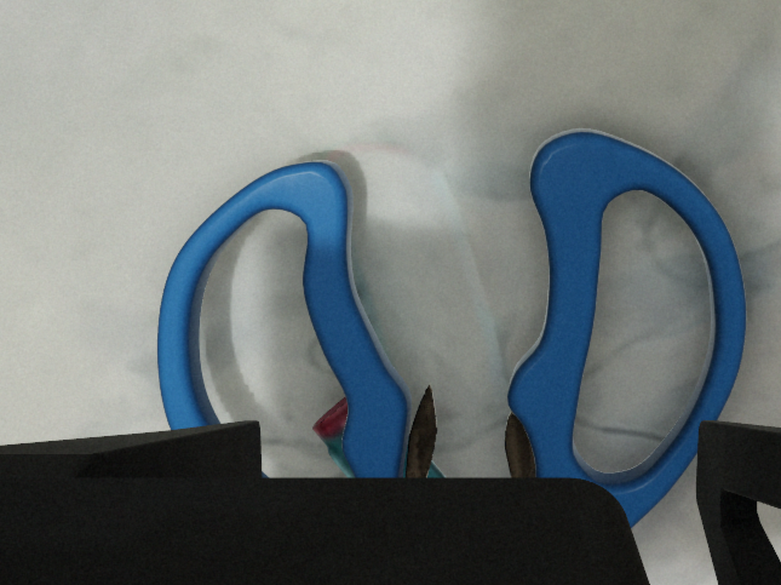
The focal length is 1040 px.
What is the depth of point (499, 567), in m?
0.083
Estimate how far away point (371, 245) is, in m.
0.239
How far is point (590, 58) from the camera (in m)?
0.222
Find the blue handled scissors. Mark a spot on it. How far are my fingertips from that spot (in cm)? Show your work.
Where the fingertips would meet: pixel (479, 459), depth ≈ 17.6 cm
Blue handled scissors: pixel (566, 178), depth ≈ 21.2 cm
Ahead = object depth − fingertip depth = 21.2 − 17.6 = 3.6 cm
Right of the fingertips ≈ 1.9 cm
Down from the fingertips ≈ -4.7 cm
Total distance = √(ahead² + right² + down²) = √(3.6² + 1.9² + (-4.7)²) = 6.2 cm
